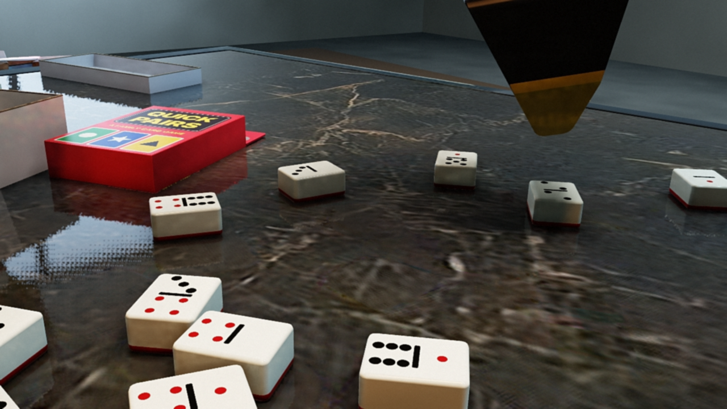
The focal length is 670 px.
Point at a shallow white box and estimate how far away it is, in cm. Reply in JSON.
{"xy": [140, 73], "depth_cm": 65.7}
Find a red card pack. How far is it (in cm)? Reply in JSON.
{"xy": [143, 140], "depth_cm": 35.9}
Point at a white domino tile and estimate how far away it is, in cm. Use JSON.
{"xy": [714, 197], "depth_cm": 33.0}
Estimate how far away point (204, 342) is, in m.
0.188
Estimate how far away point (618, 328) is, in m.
0.226
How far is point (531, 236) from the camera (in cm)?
29.9
